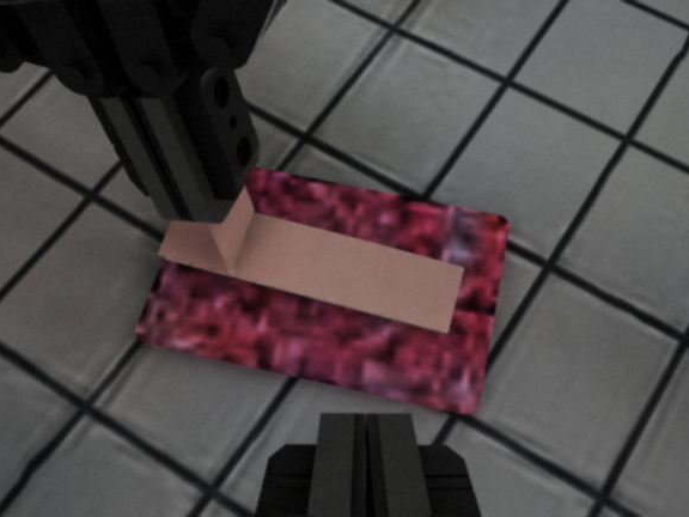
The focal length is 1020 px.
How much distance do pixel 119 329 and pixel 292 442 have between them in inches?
2.09

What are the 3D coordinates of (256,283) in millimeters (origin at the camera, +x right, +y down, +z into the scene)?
(-22, 6, 253)

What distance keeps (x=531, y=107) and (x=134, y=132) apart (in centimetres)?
12.2

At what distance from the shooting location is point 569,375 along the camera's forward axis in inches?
9.73

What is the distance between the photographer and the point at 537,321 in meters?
0.255

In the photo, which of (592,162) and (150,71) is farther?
(592,162)

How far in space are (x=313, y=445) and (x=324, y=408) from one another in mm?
96

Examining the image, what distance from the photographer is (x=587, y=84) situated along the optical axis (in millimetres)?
291

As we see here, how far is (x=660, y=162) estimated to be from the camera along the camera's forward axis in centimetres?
27.8

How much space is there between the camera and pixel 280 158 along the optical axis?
28.0 centimetres

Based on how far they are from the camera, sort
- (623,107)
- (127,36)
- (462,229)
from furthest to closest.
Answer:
(623,107)
(462,229)
(127,36)

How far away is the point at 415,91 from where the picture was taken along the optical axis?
292 mm

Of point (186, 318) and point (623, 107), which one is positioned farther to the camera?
point (623, 107)

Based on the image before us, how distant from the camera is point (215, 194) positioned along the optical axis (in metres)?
0.228

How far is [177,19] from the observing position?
194 millimetres

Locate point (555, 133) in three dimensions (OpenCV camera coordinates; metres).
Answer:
(0.059, -0.035, 0.283)

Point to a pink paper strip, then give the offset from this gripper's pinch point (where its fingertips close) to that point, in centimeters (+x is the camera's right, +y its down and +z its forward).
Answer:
[342, 260], offset (-0.3, -3.4, 10.7)

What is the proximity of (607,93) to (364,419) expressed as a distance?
6.84 inches
